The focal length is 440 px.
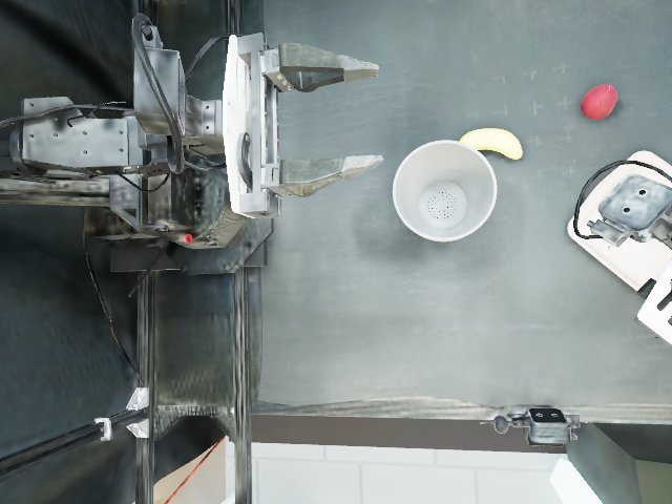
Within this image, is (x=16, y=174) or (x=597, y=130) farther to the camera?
(x=597, y=130)

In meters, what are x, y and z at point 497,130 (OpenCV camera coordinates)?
(0.221, -0.167, 0.607)

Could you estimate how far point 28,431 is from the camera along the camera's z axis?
1.857 feet

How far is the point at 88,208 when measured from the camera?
27.11 inches

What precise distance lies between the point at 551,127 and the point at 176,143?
1.792 ft

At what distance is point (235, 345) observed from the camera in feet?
2.230

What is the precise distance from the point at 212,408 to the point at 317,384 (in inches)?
6.96

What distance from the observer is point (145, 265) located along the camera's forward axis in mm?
714

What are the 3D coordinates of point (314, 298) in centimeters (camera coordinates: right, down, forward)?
(-3.3, 7.2, 67.7)

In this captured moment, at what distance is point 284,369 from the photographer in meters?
0.679

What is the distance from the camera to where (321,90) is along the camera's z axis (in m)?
0.702

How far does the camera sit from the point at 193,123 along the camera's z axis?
34.1 centimetres

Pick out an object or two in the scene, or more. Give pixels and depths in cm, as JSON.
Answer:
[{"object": "grey round bin", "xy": [465, 188], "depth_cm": 62.9}, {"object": "yellow banana", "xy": [496, 143], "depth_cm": 60.8}, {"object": "red rounded toy", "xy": [591, 104], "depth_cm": 58.7}]

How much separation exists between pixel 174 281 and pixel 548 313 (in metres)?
0.574

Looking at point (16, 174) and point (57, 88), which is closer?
point (16, 174)

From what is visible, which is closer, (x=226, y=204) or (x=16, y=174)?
(x=16, y=174)

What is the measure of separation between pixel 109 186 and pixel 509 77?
1.854 feet

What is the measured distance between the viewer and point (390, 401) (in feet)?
2.105
